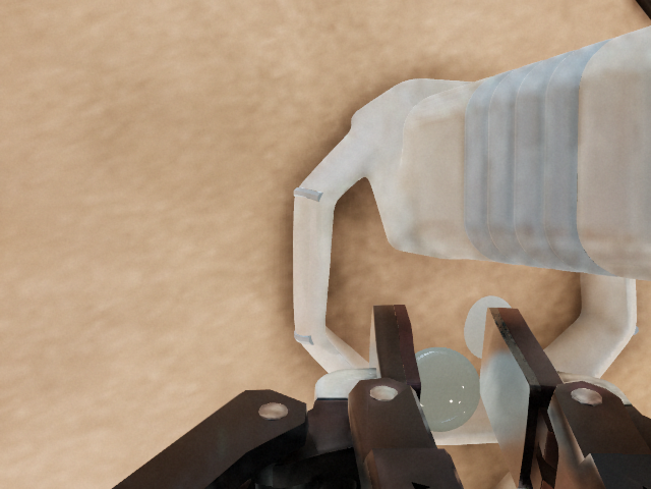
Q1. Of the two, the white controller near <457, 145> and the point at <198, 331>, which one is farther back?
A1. The point at <198, 331> is more distant.

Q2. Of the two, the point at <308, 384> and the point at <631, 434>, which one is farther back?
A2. The point at <308, 384> is more distant.

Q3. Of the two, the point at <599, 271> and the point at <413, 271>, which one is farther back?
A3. The point at <413, 271> is more distant.

